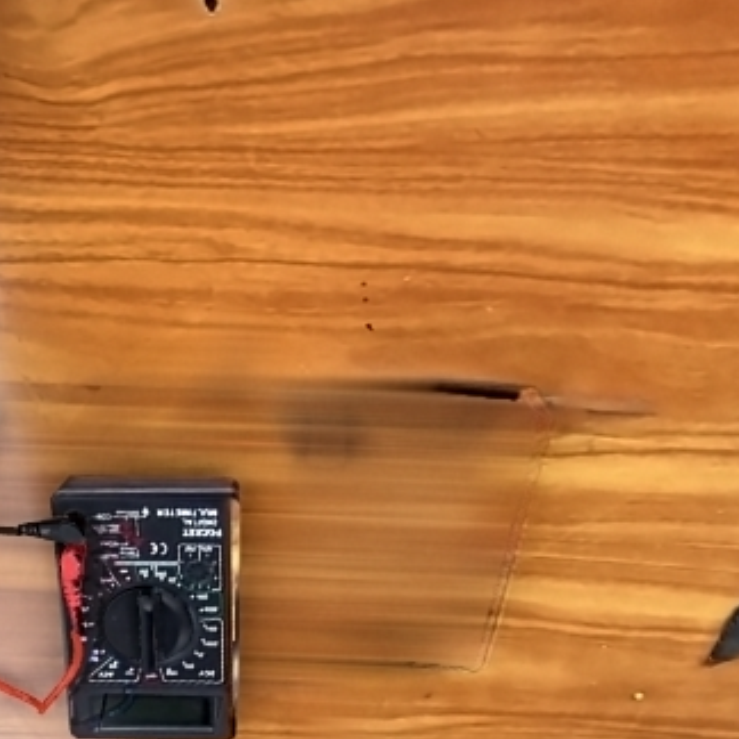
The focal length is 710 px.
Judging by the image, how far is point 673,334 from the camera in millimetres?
303

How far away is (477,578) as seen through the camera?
31.8 cm

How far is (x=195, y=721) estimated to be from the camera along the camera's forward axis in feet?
0.96

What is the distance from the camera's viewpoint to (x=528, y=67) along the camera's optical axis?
0.27m

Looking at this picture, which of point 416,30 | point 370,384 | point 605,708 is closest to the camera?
point 416,30

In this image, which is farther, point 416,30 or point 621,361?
point 621,361

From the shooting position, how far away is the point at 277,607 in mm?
307

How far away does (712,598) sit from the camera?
0.34 meters

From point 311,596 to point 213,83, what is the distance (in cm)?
20.7

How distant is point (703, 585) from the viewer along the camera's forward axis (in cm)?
33.4

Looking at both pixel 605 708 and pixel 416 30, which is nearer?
pixel 416 30

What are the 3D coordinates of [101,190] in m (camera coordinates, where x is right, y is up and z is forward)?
(-0.097, 0.063, 0.255)

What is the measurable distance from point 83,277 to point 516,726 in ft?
0.94

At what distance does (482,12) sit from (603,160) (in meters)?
0.07

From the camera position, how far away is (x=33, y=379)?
266mm

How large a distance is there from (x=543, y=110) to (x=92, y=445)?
0.20m

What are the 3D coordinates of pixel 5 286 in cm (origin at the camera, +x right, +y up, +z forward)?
(-13.8, 3.1, 25.7)

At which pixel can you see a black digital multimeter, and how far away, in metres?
[142, 589], 0.268 metres
